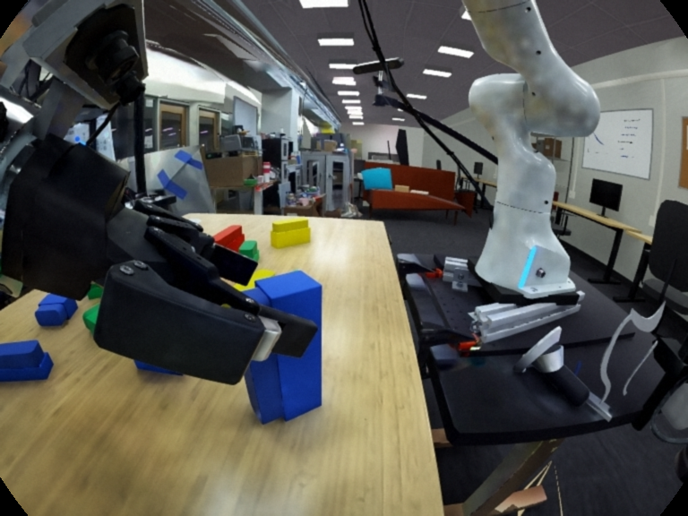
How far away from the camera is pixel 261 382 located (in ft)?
0.610

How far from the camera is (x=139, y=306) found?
0.068 meters

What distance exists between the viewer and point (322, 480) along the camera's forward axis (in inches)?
6.40

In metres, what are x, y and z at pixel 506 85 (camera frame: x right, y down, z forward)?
(0.274, -0.291, 0.356)

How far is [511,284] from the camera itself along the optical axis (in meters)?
0.426

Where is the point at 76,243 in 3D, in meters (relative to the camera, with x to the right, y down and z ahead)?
(-0.102, -0.006, 0.073)

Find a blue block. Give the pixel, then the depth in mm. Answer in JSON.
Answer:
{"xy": [62, 310], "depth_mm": 270}

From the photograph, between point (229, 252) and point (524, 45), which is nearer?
point (229, 252)

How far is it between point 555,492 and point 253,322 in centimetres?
125.7

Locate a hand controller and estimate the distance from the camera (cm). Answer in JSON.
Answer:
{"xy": [560, 375], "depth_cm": 27.9}

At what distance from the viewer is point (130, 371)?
0.234 m

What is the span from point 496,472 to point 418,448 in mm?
583

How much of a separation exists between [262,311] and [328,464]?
149 mm

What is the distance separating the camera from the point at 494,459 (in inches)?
30.52

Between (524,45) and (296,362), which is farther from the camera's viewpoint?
(524,45)

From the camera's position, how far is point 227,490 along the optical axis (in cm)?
14.3

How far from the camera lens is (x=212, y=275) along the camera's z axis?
0.112 meters

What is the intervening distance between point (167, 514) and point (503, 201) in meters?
0.580

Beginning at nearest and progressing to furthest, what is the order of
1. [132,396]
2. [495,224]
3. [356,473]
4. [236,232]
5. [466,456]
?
[356,473] < [132,396] < [495,224] < [236,232] < [466,456]
